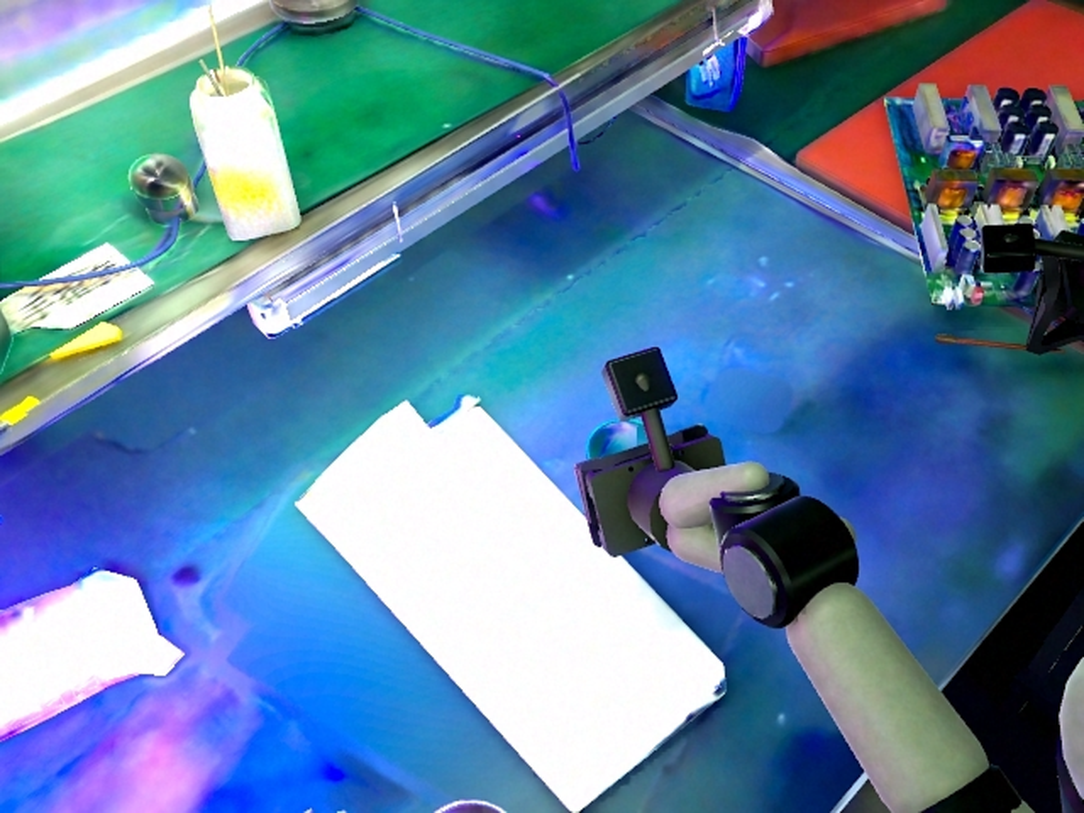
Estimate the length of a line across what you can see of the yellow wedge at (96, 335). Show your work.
Physical span: about 3.8 cm
Opposite edges: (61, 347), (118, 328)
Span in the image = sqrt((118 - 61)^2 + (347 - 328)^2) = 60 px
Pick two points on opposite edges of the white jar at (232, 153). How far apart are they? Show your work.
Physical span: about 5.3 cm
Opposite edges: (205, 161), (282, 141)
Span in the image = sqrt((282 - 205)^2 + (161 - 141)^2) = 80 px
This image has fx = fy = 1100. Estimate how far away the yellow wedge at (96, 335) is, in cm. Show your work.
Distance = focal length * physical span / span in the image = 1100 * 3.8 / 60 = 69.7 cm
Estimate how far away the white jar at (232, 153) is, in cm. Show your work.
Distance = focal length * physical span / span in the image = 1100 * 5.3 / 80 = 72.9 cm
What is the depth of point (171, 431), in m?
1.06
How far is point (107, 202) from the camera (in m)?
0.83
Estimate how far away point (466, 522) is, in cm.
97.4
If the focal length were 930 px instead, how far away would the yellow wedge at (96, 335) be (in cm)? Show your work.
Distance = focal length * physical span / span in the image = 930 * 3.8 / 60 = 58.9 cm
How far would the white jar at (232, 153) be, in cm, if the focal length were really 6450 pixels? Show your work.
Distance = focal length * physical span / span in the image = 6450 * 5.3 / 80 = 427.3 cm
